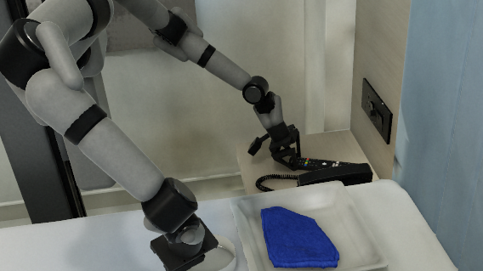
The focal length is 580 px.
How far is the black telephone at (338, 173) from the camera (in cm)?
153.9
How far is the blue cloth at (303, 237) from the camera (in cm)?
111.5
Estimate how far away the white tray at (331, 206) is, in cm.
112.3
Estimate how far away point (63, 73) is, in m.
0.768
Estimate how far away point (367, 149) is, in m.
1.692
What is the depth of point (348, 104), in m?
1.802
